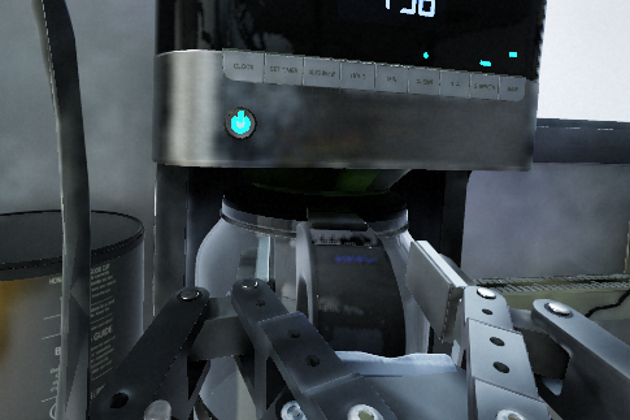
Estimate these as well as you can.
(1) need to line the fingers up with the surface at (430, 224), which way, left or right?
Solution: right
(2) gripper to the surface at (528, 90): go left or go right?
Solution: right
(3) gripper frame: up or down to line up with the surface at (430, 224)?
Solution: down
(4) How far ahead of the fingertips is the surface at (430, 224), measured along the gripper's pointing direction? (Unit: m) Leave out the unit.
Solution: 0.089
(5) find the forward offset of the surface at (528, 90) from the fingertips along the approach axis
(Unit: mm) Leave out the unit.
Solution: 33
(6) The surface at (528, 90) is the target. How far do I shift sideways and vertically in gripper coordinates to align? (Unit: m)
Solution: right by 0.093 and up by 0.071
